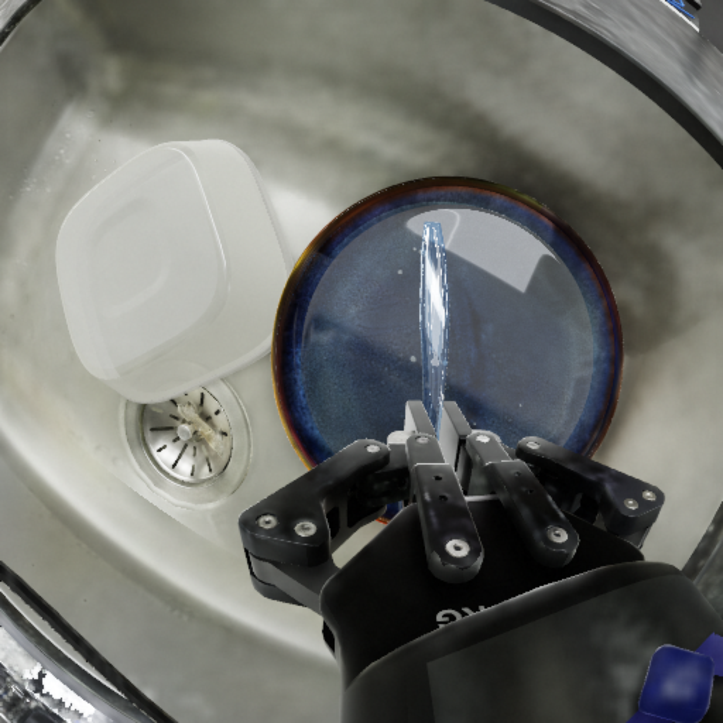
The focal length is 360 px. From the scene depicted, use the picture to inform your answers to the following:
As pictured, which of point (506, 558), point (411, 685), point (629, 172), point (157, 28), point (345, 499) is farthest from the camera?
point (157, 28)

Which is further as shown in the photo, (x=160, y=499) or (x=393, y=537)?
(x=160, y=499)

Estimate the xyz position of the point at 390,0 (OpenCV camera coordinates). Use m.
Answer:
(0.013, -0.167, 0.104)

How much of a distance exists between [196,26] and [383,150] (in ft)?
0.563

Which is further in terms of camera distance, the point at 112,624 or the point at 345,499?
the point at 112,624

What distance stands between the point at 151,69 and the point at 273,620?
0.489m

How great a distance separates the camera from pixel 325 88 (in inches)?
7.66

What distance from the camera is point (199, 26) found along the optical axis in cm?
15.2

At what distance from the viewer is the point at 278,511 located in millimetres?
84

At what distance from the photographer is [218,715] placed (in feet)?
0.444

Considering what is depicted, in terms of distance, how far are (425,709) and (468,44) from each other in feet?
0.702

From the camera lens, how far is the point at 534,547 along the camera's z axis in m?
0.068

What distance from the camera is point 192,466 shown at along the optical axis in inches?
10.11

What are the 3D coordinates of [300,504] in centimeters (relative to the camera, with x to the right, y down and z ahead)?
(-1.6, 3.7, 8.7)

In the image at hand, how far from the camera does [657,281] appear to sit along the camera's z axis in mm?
179

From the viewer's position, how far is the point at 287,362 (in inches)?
8.02

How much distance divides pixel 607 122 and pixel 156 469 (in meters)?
0.372
